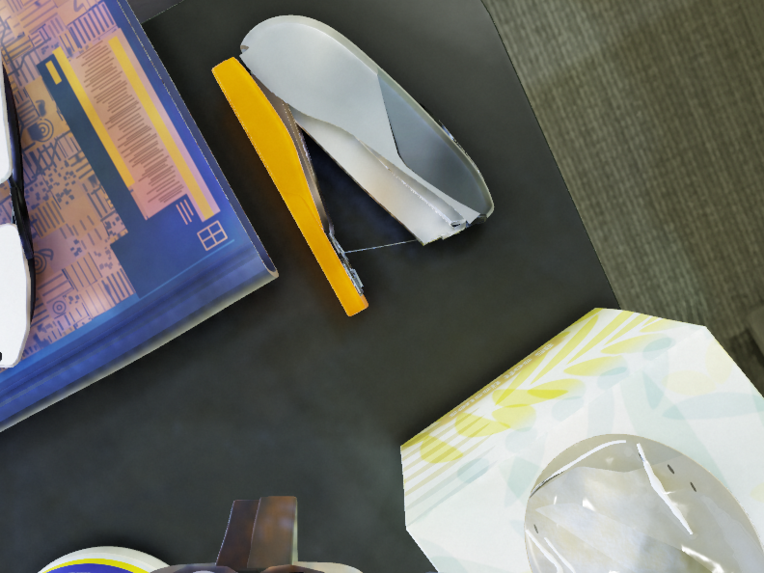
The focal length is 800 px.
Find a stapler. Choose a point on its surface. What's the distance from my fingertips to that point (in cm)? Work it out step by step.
Where the fingertips would meet: pixel (265, 551), depth ~ 15.6 cm
Stapler: pixel (371, 112), depth ~ 34.3 cm
Forward = object depth - fingertip depth = 34.3 - 15.6 = 18.7 cm
Right of the fingertips ~ 3.5 cm
Down from the fingertips ~ -14.5 cm
Straight-line distance = sqrt(forward**2 + right**2 + down**2) = sqrt(18.7**2 + 3.5**2 + (-14.5)**2) = 23.9 cm
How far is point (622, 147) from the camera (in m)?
1.052
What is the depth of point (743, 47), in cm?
102.5
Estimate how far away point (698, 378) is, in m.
0.248
